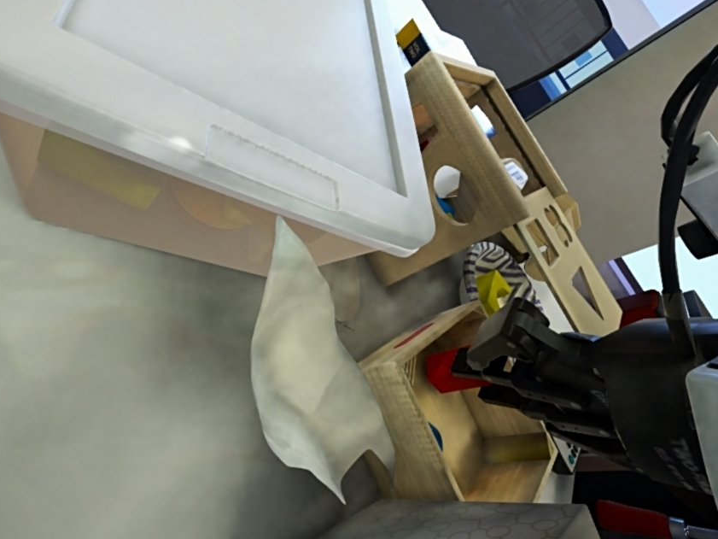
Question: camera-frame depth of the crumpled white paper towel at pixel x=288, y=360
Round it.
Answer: 8 in.

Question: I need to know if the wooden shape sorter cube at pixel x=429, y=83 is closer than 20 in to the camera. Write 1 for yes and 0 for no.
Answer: 1

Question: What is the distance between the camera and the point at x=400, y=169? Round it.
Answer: 8 in.

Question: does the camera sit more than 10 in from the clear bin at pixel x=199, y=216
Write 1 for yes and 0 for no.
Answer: 0

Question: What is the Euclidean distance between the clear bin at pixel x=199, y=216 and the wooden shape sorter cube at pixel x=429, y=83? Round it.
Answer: 8 in.

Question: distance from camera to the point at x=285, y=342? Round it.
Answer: 7 in.

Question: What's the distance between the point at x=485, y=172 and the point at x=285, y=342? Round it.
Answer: 7 in.

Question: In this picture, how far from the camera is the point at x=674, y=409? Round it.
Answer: 7 in.

